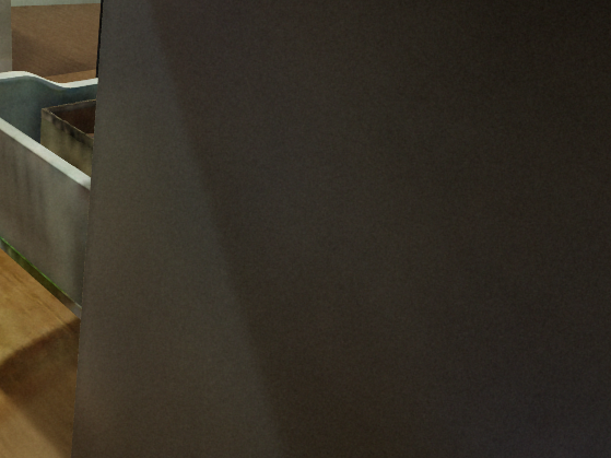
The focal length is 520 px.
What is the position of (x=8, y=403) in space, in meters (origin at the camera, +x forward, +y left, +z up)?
(0.686, 0.419, -0.248)

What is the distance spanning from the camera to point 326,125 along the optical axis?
0.23 m

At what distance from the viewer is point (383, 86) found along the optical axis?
208mm

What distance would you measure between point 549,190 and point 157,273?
0.22 meters

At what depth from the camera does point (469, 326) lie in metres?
0.23

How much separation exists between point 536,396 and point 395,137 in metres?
0.11

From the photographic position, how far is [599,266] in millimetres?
197

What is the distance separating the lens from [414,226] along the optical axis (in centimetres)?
22.3

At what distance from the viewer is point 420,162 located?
212 mm

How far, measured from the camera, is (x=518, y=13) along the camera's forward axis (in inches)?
7.05

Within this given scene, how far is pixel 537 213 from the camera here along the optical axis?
0.655 ft

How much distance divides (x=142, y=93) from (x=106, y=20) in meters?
0.05

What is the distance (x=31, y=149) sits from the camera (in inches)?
15.17

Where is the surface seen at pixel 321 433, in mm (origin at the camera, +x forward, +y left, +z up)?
(292, -6, -108)

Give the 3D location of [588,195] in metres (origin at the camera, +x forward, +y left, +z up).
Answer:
(0.190, -0.090, 0.012)

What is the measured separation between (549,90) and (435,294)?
89mm
